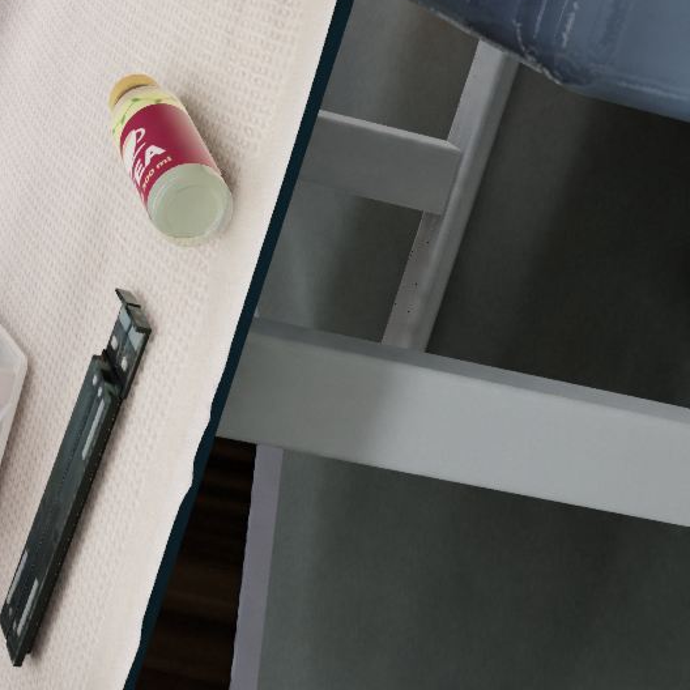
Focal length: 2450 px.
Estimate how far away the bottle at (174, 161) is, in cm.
160.3
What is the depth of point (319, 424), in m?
1.741
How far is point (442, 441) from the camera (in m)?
1.774
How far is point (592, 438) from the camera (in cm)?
181.0
